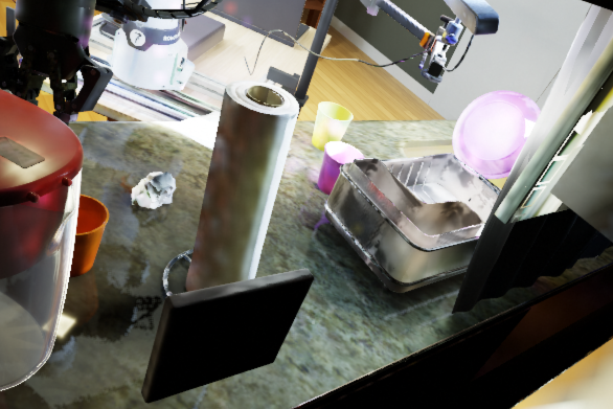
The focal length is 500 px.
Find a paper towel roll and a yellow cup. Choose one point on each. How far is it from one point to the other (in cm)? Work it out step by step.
Paper towel roll: pixel (225, 249), depth ≈ 60.2 cm
Yellow cup: pixel (326, 127), depth ≈ 106.5 cm
Difference in the image plane ≈ 24.4 cm
Depth difference = 106.5 − 60.2 = 46.3 cm
Straight-line distance = √(difference in the image plane² + depth difference²) = √(24.4² + 46.3²) = 52.3 cm
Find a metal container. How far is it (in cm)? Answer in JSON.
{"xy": [429, 231], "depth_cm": 87.3}
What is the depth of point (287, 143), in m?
0.554
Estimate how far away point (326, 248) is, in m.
0.848
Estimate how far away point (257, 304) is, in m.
0.387
